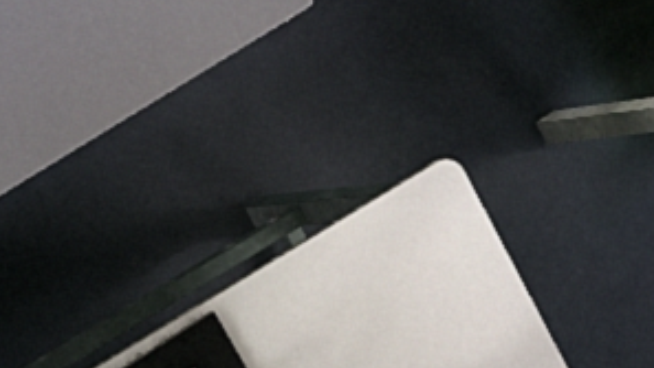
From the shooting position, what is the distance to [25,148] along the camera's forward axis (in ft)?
10.411

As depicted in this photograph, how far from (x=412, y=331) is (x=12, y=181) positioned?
1.515 m

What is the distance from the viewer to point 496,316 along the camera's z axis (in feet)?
15.277

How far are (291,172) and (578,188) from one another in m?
0.495

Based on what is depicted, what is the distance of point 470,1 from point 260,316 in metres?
1.073

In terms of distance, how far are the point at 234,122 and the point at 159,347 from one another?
2.937 ft

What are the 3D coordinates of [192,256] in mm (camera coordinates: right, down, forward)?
(-208, 113, 5262)

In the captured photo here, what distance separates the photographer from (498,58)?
5459 mm

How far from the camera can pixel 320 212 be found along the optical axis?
16.433ft

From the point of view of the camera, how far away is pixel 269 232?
505.4 cm

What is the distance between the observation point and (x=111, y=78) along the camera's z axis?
3206 mm

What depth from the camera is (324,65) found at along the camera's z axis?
17.559 feet

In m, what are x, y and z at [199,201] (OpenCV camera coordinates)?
(-0.198, 0.027, 5.269)

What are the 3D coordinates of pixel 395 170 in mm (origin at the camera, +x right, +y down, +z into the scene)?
(108, -21, 5388)

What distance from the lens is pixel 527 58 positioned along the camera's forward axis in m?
5.477

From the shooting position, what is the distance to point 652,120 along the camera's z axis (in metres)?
5.102
